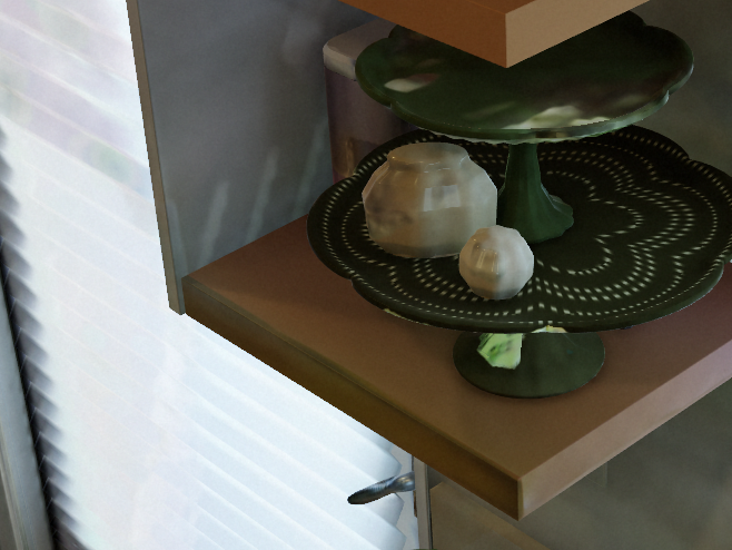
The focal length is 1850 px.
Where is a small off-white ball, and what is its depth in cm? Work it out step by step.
Location: (504, 268)
Opposite edges: (459, 262), (533, 262)
Apparent span = 533 - 459 = 74 px
True span ≈ 5.0 cm
Distance = focal length · true span / apparent span = 1850 · 5.0 / 74 = 125.0 cm
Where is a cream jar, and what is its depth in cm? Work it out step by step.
Location: (435, 216)
Opposite edges: (362, 200), (497, 200)
Apparent span = 497 - 362 = 135 px
True span ≈ 9.4 cm
Distance = focal length · true span / apparent span = 1850 · 9.4 / 135 = 128.8 cm
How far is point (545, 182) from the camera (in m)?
1.386
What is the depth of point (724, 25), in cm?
139.1
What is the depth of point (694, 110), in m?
1.451
